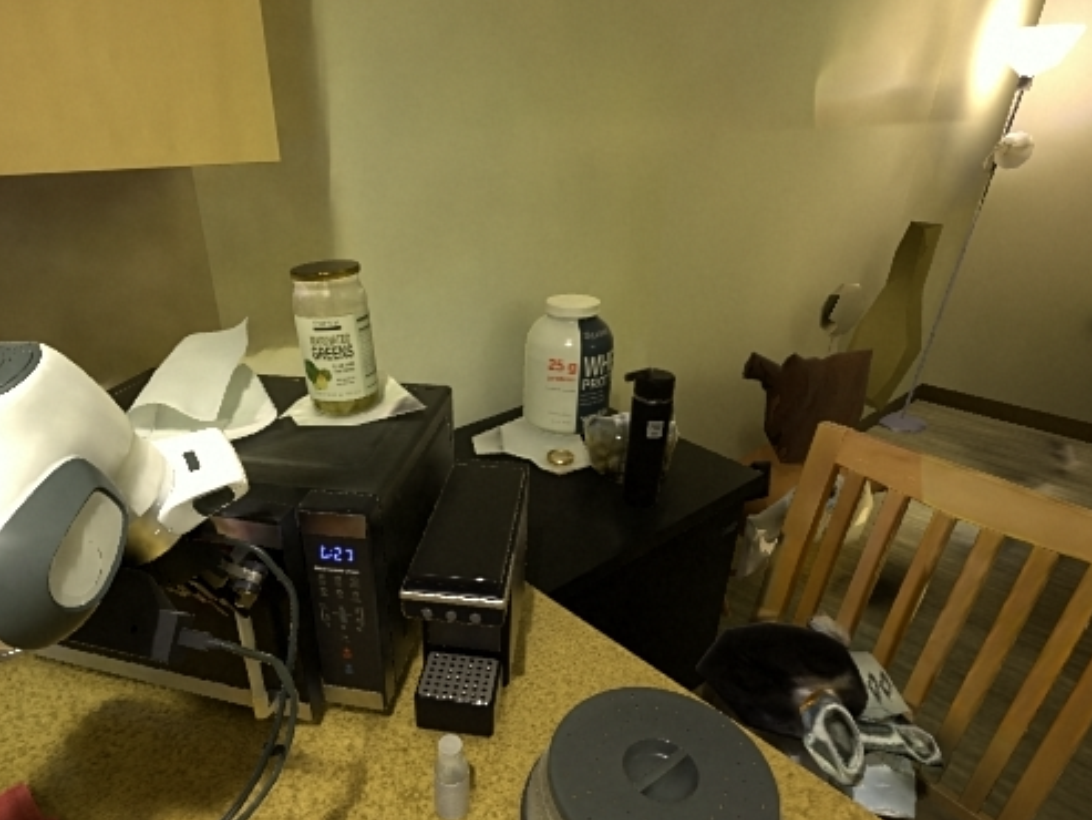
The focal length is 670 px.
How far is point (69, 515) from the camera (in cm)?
38.0
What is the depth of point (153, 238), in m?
1.063
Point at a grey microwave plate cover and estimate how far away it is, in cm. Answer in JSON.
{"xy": [681, 761], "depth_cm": 65.3}
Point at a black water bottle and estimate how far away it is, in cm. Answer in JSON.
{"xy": [652, 446], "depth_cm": 120.0}
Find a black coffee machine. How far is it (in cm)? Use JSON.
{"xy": [461, 566], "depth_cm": 71.5}
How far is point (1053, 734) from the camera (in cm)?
90.3
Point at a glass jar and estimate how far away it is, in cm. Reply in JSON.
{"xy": [340, 344], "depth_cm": 81.3}
